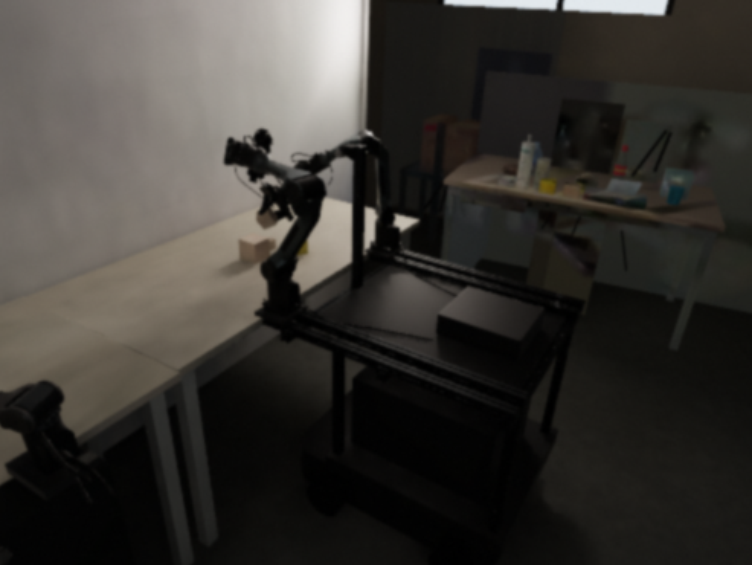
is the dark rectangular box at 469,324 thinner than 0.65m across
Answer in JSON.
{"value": true}
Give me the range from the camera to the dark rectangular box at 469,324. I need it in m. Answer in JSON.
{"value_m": 1.60}
